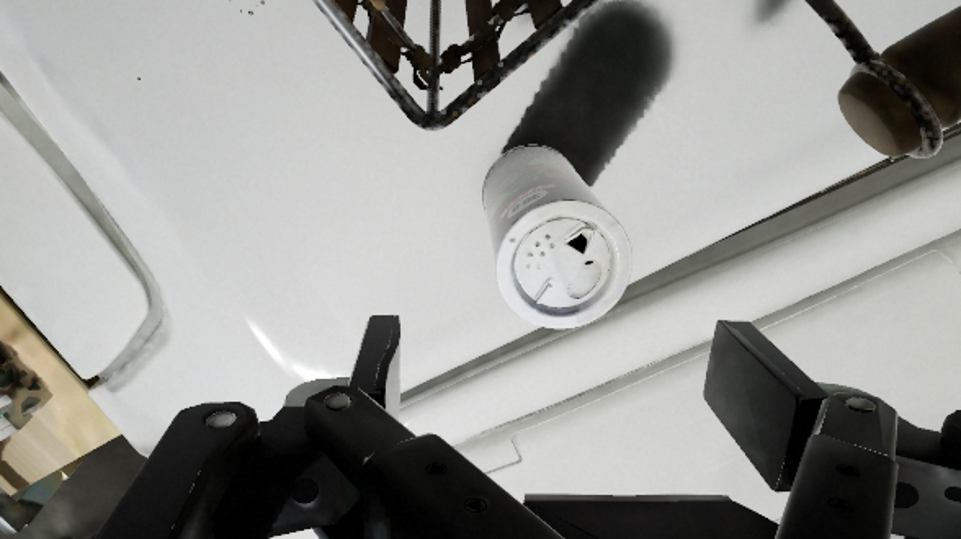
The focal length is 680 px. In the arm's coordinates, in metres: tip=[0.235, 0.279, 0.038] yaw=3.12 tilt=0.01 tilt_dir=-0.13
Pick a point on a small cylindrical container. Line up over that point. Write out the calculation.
Small cylindrical container: at (556, 288)
Going straight down, the gripper lands at: (532, 281)
Error right in the image: about 0.007 m
Error up in the image: about -0.003 m
Image right, in the arm's axes = (cos(yaw), sin(yaw)) = (cos(3.12), sin(3.12)) = (-1.000, 0.022)
Image up, in the arm's axes = (-sin(yaw), cos(yaw)) = (-0.022, -1.000)
Move = error right * image right + error up * image up = 0.007 * (-1.000, 0.022) + (-0.003) * (-0.022, -1.000) = (-0.007, 0.003) m
New position = tip + move = (0.235, 0.279) + (-0.007, 0.003) = (0.228, 0.282) m
Distance to move = sqrt((-0.007)^2 + 0.003^2) = 0.008 m
Lined up already (within 0.02 m)? 0.008 < 0.02, so yes
